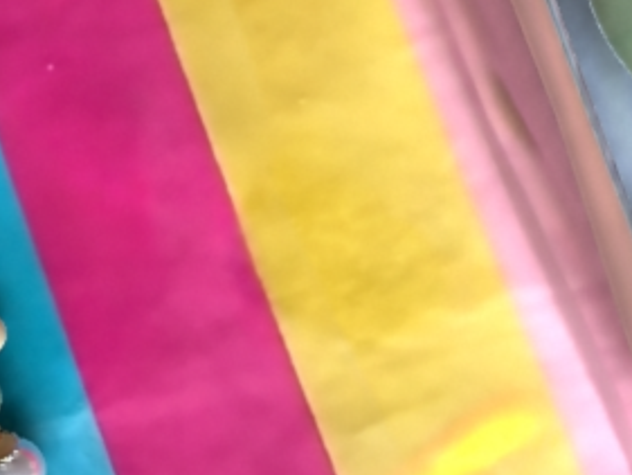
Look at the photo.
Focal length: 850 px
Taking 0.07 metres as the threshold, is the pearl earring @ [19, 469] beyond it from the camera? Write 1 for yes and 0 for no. 1
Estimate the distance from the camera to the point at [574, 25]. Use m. 0.185
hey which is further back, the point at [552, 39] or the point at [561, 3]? point at [561, 3]
